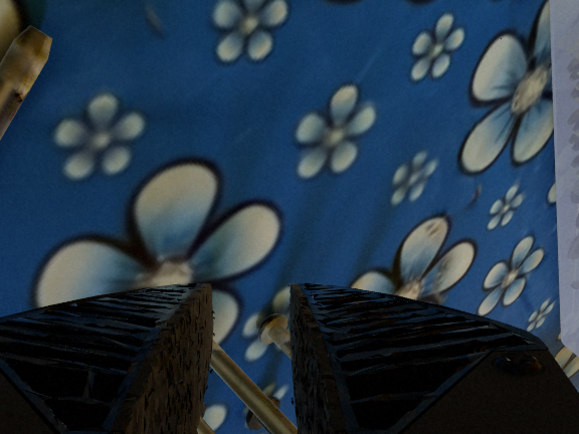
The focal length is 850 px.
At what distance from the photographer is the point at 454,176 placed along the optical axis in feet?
0.797

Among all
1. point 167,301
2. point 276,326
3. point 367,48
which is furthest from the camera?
point 276,326

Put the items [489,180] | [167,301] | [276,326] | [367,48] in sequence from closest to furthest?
[167,301] → [367,48] → [276,326] → [489,180]

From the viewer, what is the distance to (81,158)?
15.0 centimetres

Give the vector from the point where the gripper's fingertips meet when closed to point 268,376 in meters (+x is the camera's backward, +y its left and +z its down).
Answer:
(-0.091, -0.001, 0.028)

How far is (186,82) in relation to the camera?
0.156 metres

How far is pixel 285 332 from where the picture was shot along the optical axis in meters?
0.215

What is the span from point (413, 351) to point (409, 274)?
16.4cm

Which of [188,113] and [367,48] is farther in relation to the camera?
[367,48]

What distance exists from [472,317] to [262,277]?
0.102 metres

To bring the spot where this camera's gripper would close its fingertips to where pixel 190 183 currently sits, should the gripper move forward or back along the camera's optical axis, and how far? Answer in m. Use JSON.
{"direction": "forward", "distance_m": 0.027}

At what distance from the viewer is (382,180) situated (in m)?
0.219

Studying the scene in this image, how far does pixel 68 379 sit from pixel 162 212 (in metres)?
0.082

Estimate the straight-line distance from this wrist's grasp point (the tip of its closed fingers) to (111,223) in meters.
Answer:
0.037

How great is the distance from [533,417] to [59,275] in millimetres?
106

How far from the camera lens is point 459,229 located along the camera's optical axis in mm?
264

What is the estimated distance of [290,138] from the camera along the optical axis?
0.185 meters

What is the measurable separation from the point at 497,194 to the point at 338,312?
6.61 inches

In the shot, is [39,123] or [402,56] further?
[402,56]

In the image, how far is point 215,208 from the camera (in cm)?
18.1

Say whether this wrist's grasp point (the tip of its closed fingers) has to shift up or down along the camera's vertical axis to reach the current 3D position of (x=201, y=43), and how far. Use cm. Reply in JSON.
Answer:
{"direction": "up", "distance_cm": 4.8}

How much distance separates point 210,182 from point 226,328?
0.158 ft

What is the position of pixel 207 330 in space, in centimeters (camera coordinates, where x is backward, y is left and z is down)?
(-13.6, 1.3, 1.8)

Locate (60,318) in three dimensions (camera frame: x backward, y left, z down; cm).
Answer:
(-10.9, 2.9, 1.3)

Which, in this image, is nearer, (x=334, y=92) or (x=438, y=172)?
(x=334, y=92)

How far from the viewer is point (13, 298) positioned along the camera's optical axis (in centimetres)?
15.7

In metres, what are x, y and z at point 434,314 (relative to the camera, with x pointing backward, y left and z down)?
(-0.111, -0.019, 0.013)
